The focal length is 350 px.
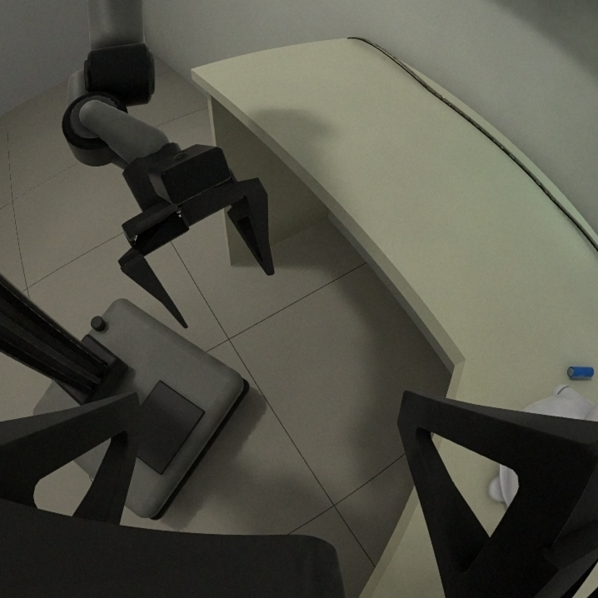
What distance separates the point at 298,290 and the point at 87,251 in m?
0.849

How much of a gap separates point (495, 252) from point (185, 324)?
406mm

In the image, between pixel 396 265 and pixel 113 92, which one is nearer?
pixel 113 92

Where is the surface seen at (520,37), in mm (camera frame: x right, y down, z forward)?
(419, -475, 427)

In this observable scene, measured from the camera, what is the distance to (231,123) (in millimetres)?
722

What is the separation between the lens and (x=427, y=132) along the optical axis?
0.540 meters

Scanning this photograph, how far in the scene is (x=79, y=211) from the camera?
1.294m

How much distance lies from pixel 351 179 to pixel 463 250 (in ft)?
0.579

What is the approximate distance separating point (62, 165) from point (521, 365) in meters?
1.982

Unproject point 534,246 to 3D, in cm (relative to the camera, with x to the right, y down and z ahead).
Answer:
(36.1, -8.3, 45.1)

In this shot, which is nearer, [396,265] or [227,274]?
[396,265]

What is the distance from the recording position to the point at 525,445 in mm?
55

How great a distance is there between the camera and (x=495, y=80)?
52.8cm

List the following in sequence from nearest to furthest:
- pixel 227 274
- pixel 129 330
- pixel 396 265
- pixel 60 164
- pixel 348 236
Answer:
pixel 396 265 → pixel 129 330 → pixel 227 274 → pixel 348 236 → pixel 60 164

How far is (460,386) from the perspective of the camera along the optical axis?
1.117 ft

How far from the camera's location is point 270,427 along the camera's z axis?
995 millimetres

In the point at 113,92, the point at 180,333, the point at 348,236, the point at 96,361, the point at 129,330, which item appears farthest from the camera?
the point at 348,236

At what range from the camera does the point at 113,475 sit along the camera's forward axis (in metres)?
0.080

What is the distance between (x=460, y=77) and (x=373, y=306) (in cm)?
80.2

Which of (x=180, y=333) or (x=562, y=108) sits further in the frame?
(x=180, y=333)

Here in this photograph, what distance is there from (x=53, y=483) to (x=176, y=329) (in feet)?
2.237

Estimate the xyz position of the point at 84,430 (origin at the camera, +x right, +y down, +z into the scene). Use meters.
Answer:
(-0.049, 0.030, 0.066)

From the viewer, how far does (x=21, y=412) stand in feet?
2.921
